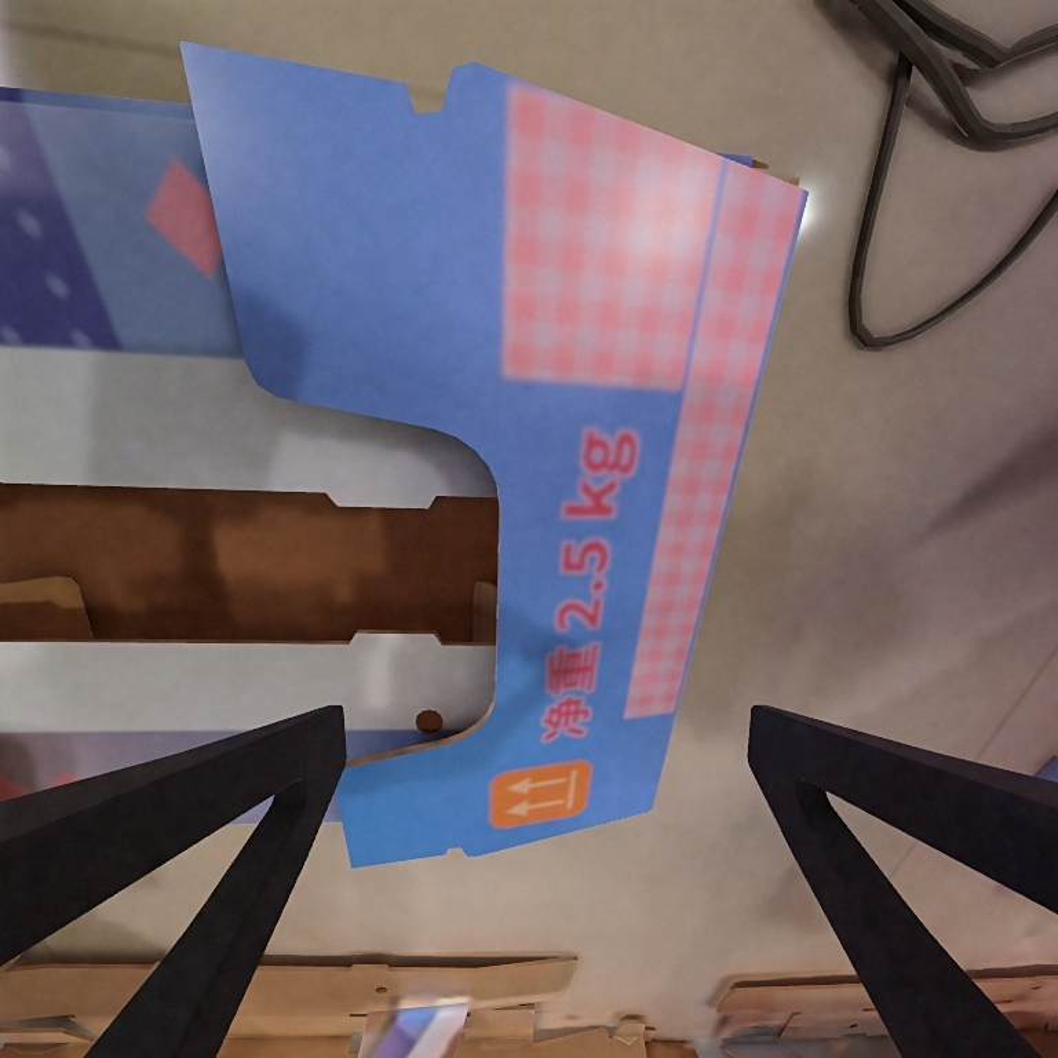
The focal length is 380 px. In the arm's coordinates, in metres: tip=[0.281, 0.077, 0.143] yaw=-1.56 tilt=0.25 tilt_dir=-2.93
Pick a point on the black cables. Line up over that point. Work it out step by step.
Black cables: at (920, 21)
Where the gripper would land: (534, 618)
Gap right in the image ~ 0.151 m
Gap up in the image ~ 0.198 m
Image right, in the arm's axes = (cos(yaw), sin(yaw)) = (cos(-1.56), sin(-1.56)) = (0.011, -1.000)
Image up, in the arm's axes = (-sin(yaw), cos(yaw)) = (1.000, 0.011)
Move = gap right * image right + gap up * image up = 0.151 * (0.011, -1.000) + 0.198 * (1.000, 0.011) = (0.200, -0.149) m
New position = tip + move = (0.281, 0.077) + (0.200, -0.149) = (0.481, -0.072) m
Distance to move = sqrt(0.200**2 + (-0.149)**2) = 0.249 m
Lined up already (within 0.02 m)? 0.249 >= 0.02, so no
